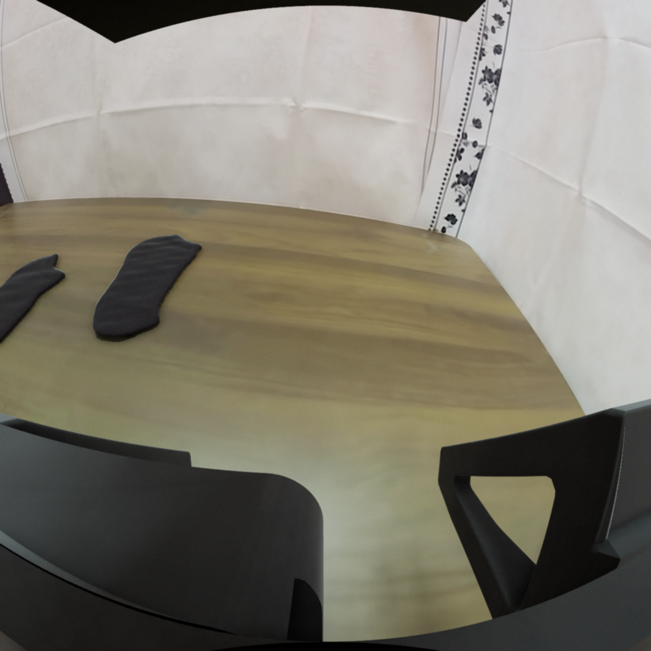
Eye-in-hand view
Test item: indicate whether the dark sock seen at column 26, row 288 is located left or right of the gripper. From what I can see, left.
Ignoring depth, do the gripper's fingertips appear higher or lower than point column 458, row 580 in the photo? In the photo, the gripper's fingertips appear higher than point column 458, row 580.
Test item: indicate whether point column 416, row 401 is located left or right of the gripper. From what I can see, right.
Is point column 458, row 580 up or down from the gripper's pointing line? The gripper should go down.
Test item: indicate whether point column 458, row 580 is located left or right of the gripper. From what I can see, right.
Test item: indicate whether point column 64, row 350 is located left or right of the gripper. From what I can see, left.
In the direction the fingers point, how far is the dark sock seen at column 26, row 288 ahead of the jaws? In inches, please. About 5.4 in.
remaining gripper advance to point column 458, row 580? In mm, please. Approximately 26 mm.
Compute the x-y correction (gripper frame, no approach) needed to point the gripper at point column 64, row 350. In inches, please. Move 8.1 in left and 1.4 in up.
